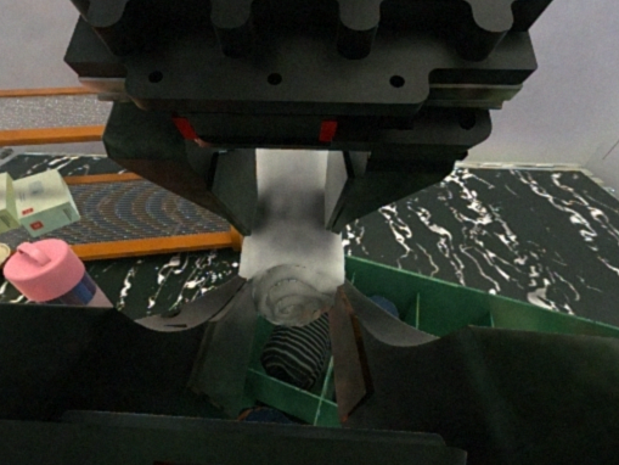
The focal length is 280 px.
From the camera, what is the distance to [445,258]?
1.275 ft

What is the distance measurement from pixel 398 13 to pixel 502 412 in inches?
2.18

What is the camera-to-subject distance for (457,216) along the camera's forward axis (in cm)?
45.1

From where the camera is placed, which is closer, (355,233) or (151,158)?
(151,158)

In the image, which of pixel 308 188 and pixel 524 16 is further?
pixel 308 188

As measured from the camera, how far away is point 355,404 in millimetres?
84

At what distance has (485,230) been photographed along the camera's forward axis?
43.0 cm

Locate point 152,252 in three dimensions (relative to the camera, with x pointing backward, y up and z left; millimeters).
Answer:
(-348, -24, 198)

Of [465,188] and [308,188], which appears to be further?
[465,188]

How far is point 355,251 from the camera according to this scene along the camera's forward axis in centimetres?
39.1

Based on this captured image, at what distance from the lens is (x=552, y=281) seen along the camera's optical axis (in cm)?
36.9

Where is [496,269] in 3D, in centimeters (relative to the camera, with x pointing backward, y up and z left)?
(-37.9, -4.5, -23.6)

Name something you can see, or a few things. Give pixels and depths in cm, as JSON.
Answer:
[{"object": "small pale green box", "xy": [48, 211], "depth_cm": 34.9}]

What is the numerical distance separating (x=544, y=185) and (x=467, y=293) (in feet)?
1.329

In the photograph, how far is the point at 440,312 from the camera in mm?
278

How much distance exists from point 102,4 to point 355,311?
0.092 meters

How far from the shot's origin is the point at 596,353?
3.3 centimetres
